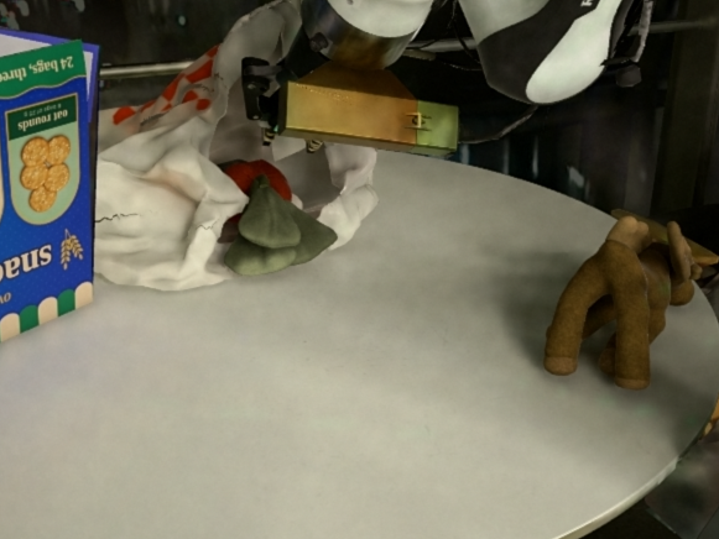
<question>Given 2000 millimetres, is the green plush toy at [271, 204] nearer the camera than that? Reply YES or NO.</question>
<answer>YES</answer>
<question>does the brown plush toy at [657, 281] sit further than 1000 millimetres away from the lens
Reply YES or NO.</question>
<answer>NO</answer>
<question>Find the depth of the spot at [401, 258]. (in mm) Spell it out.</question>
<answer>One thousand thirty-two millimetres</answer>
<question>From the camera's point of view, is the spot at [175, 127] or the spot at [11, 174] farther away?</question>
<answer>The spot at [175, 127]</answer>
<question>farther from camera: the spot at [314, 233] or the spot at [376, 373]?</question>
<answer>The spot at [314, 233]</answer>
<question>Camera-to-spot at [391, 303] range, in mm? Spell it out.</question>
<answer>Nine hundred thirty-seven millimetres</answer>
<question>Say how far the brown plush toy at [657, 281] is from the spot at [391, 303]. (in mm) Spell it out.</question>
<answer>Two hundred thirty-six millimetres</answer>
